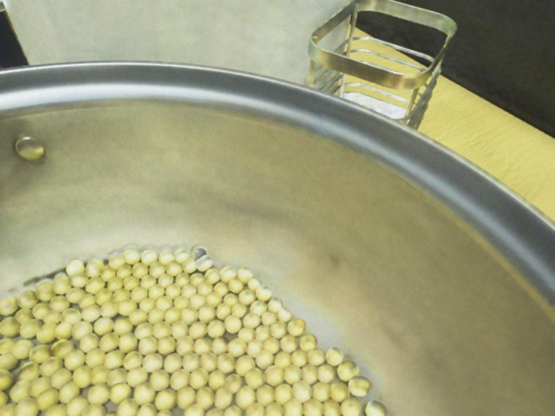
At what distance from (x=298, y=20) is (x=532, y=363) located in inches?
9.40

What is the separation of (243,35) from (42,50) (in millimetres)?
115

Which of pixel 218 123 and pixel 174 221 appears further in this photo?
pixel 174 221

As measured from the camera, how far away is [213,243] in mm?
183

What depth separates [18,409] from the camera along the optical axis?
13.6 centimetres

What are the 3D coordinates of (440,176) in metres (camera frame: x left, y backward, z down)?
(-0.053, -0.126, -0.010)

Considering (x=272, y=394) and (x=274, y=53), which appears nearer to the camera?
(x=272, y=394)

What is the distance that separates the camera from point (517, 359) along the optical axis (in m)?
0.11

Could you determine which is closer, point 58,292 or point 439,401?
point 439,401

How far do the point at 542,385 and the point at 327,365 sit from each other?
71mm

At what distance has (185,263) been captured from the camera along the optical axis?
17.5cm

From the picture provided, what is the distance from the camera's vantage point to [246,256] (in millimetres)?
180

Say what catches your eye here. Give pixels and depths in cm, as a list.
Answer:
- wire basket (390, 79): 22.2 cm

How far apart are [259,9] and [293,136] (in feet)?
0.44

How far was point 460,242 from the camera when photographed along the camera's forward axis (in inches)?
4.81

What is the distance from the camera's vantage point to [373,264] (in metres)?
0.15

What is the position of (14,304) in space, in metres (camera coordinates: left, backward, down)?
(0.109, -0.160, 0.040)

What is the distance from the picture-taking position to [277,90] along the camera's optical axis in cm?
15.0
